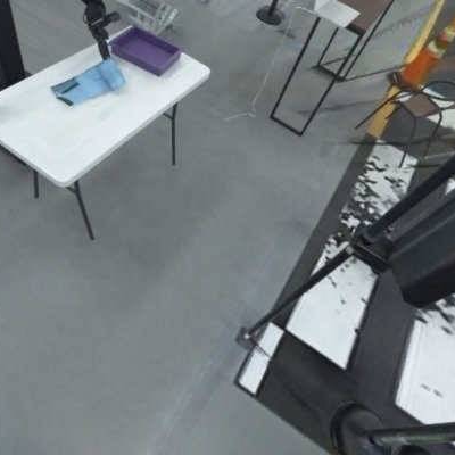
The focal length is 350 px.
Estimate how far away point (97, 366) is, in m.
1.78
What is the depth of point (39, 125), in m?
1.57
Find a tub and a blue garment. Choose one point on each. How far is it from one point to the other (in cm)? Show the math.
Tub: at (146, 46), depth ~ 205.7 cm
Blue garment: at (90, 88), depth ~ 175.2 cm
Difference in the image plane ~ 44.6 cm
Depth difference = 205.7 - 175.2 = 30.5 cm
Total distance = sqrt(difference in the image plane**2 + depth difference**2) = sqrt(44.6**2 + 30.5**2) = 54.0 cm
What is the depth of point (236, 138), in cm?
291.5
